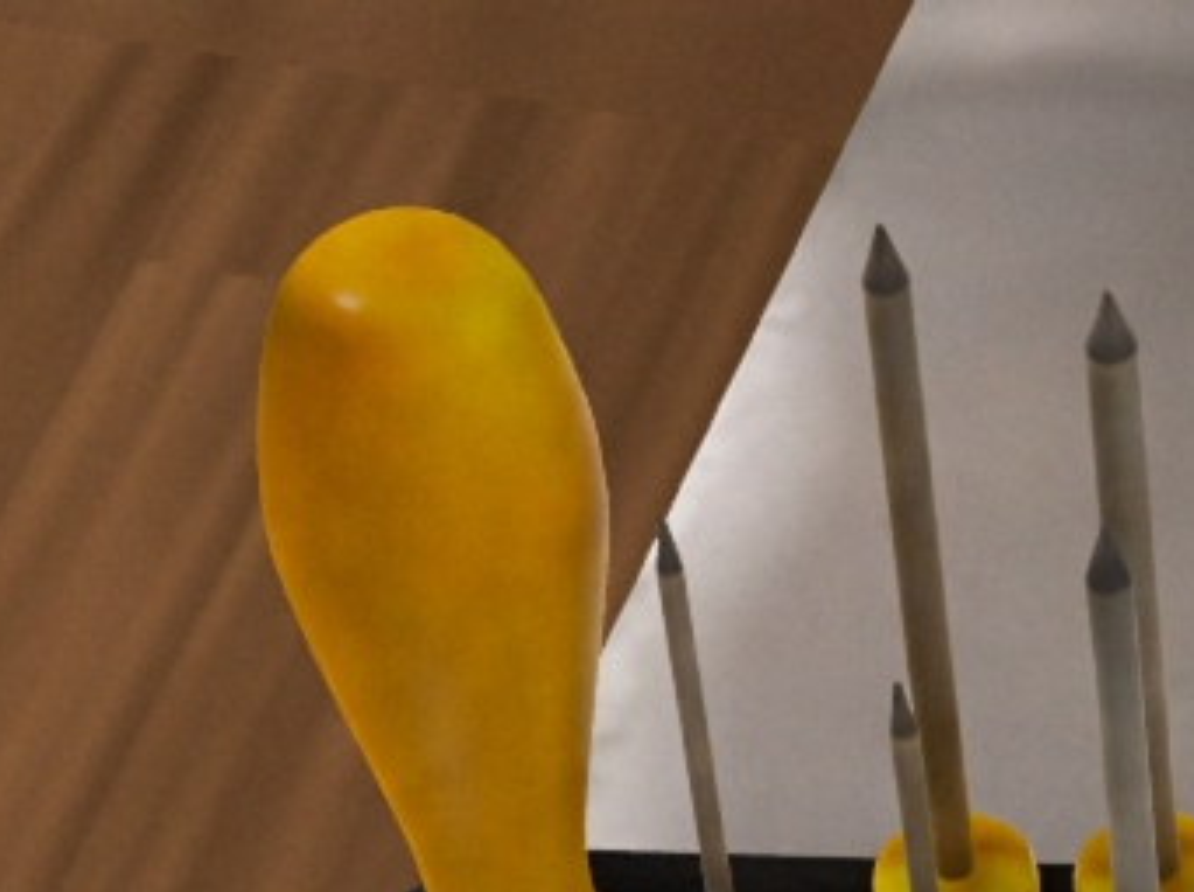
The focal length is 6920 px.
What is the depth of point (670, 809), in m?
0.713
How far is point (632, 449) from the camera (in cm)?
177.8
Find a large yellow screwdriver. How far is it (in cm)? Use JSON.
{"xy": [432, 480], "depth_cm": 56.5}
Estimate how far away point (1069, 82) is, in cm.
77.8
